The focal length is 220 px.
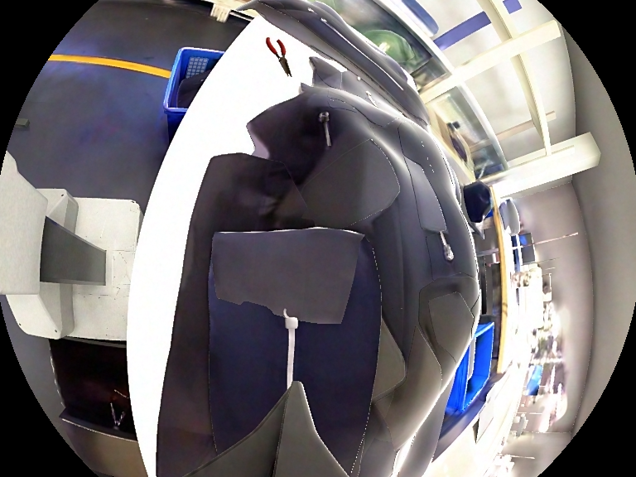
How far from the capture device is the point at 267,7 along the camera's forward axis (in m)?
0.293

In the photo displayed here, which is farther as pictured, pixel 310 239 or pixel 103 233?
pixel 103 233

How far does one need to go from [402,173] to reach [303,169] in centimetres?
11.5

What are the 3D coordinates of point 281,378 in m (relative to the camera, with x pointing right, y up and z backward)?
(-0.032, -0.125, -0.170)

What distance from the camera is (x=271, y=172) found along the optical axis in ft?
0.755

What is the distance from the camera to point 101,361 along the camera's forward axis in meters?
0.456

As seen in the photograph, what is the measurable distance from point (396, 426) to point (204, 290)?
0.258 meters

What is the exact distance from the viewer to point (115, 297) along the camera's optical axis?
0.517m

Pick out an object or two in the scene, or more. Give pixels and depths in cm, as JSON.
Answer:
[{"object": "dark garment", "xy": [322, 27], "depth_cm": 37.0}, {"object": "red handled pliers", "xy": [281, 60], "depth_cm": 29.2}]

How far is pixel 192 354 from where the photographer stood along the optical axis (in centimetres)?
16.0

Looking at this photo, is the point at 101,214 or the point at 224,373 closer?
the point at 224,373

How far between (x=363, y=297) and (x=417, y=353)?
91mm

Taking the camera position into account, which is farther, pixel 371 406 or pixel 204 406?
pixel 371 406

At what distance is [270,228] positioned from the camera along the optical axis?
20.7 centimetres

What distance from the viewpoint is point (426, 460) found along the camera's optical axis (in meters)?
0.298

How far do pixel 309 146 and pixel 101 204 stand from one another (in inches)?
32.50

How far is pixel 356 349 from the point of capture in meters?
0.177

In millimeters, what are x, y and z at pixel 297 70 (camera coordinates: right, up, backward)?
(-36, 299, -319)
